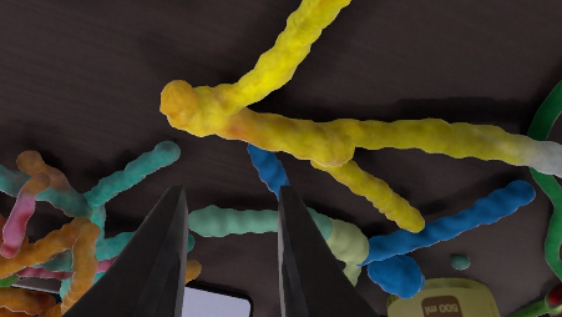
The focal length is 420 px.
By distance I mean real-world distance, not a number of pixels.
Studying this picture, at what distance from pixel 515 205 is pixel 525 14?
8.5 cm

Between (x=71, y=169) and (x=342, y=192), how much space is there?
0.12 m

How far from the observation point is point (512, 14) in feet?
0.42

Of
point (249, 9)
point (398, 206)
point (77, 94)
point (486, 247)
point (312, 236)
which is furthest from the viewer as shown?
point (486, 247)

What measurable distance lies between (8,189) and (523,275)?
0.27 metres

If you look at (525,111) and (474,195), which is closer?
(525,111)

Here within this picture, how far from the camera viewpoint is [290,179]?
18.7 cm

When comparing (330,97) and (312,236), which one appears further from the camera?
(330,97)

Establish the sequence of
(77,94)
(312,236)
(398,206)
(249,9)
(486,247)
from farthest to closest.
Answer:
1. (486,247)
2. (398,206)
3. (77,94)
4. (249,9)
5. (312,236)

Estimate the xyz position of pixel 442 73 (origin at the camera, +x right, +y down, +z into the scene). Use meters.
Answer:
(0.054, -0.029, 0.143)

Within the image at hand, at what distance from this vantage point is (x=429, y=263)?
24.8 cm

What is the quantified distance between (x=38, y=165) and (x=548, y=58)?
188mm

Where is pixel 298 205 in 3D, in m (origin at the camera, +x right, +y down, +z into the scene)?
(0.004, 0.010, 0.089)

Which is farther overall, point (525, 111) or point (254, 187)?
point (254, 187)

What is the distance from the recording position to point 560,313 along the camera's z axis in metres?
0.27

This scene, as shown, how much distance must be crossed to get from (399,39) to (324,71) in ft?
0.08

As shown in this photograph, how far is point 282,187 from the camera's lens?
0.316 ft

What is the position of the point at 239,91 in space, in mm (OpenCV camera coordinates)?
(-13, -21, 131)

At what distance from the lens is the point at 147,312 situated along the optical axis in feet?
0.22

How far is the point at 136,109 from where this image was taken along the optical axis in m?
0.15

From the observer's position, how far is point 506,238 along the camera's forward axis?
226 mm

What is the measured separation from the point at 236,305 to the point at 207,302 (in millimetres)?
19

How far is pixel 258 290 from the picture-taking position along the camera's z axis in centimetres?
27.8
